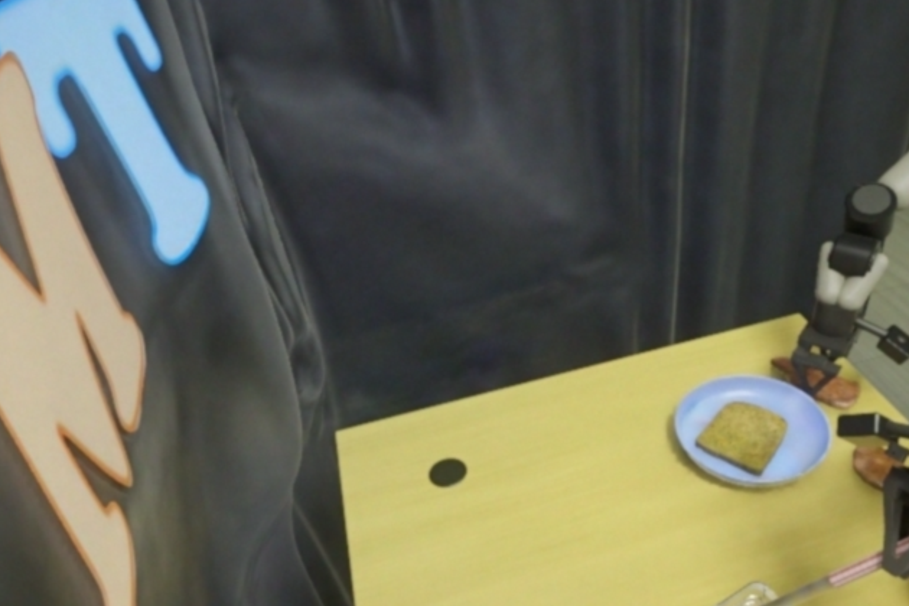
What's the camera depth reading for the toast slice at [751, 432], in mm? Digits only.
=> 1023
Looking at the picture, what's the actual width of the toast slice at [751, 432], in mm? Digits only.
=> 100
Checking: how far is the light blue plate at [804, 442] from the toast slice at [751, 432], in mm? Digits only.
=> 75
Who is nearer to the camera, the light blue plate at [804, 442] or the striped rod at [866, 564]?
=> striped rod
